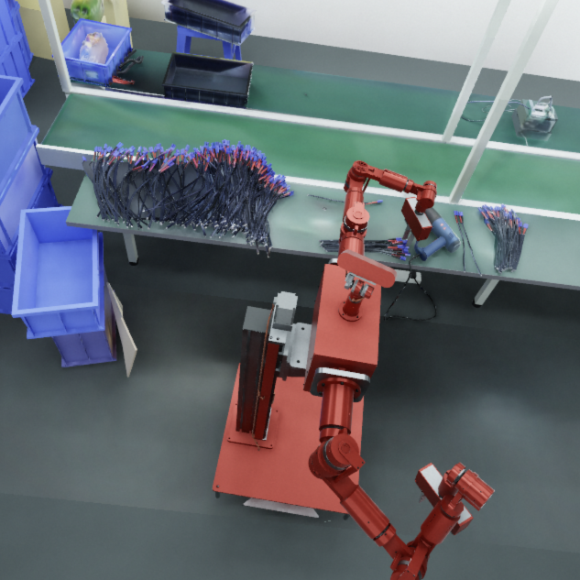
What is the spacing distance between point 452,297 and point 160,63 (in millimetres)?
2003

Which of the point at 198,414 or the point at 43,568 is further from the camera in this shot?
the point at 198,414

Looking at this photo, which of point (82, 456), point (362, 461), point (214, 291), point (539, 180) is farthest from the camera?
point (214, 291)

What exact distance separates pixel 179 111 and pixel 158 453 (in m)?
1.59

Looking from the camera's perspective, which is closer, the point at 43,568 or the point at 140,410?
the point at 43,568

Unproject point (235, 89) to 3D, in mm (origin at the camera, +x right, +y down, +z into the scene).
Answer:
(-276, -1006, 2769)

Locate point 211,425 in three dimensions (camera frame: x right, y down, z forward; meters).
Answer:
(-0.362, 0.623, 2.538)

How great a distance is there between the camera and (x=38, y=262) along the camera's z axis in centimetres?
237.1

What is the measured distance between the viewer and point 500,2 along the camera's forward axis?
84.17 inches

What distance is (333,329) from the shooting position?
4.850ft

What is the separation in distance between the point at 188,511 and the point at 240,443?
0.40 metres

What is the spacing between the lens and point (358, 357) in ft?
4.71

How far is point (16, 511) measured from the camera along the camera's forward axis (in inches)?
88.43

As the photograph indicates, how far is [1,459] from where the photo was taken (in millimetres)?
2356

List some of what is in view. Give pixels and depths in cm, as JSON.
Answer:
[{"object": "blue plastic bin", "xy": [57, 296], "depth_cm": 228.6}, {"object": "black plastic tray", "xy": [191, 75], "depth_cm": 279.6}, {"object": "beige panel", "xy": [129, 361], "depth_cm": 244.1}, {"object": "blue heat gun", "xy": [448, 238], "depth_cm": 225.8}]

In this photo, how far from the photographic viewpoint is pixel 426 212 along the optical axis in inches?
91.84

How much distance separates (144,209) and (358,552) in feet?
5.44

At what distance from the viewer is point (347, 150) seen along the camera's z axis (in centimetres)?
261.0
